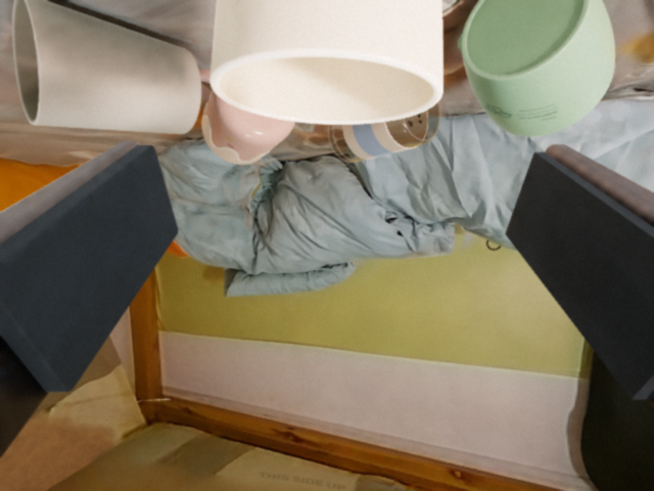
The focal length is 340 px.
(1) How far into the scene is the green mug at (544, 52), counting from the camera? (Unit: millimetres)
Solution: 208 mm
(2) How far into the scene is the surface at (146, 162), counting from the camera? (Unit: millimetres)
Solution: 68 mm
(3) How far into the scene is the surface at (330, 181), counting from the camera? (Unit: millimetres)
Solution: 685 mm
